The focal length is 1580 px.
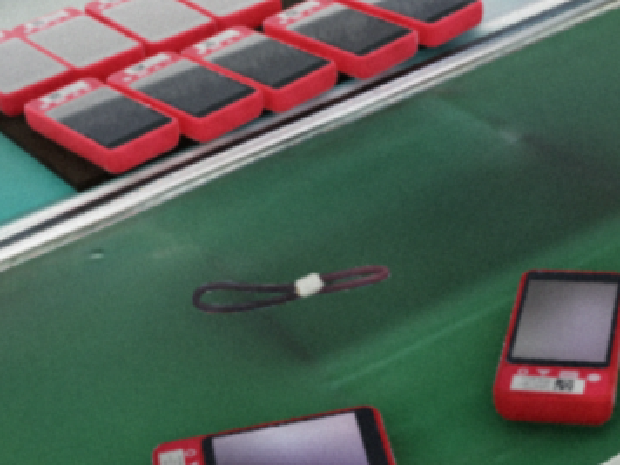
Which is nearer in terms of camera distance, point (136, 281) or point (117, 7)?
point (136, 281)

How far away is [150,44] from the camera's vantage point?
1.242m

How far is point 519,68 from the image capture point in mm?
1197

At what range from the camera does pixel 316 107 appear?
1174 mm

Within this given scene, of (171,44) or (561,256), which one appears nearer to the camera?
(561,256)

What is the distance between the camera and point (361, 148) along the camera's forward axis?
44.04 inches

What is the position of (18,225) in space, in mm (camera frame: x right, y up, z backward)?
(-199, 5, -1079)

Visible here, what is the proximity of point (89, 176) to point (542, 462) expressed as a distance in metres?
0.435

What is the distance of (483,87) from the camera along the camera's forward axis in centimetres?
117.7

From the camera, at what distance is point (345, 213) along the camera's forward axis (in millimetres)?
1045

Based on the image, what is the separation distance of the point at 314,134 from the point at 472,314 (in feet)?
0.851

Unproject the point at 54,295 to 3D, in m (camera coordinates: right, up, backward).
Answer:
(-0.161, -0.040, -1.002)

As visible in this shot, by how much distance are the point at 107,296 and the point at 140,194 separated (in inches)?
4.86

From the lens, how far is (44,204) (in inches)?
43.30

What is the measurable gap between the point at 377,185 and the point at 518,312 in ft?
0.695

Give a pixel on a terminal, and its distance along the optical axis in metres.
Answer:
[211, 94], 1.150 metres

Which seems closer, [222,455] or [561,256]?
[222,455]

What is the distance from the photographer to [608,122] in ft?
3.636
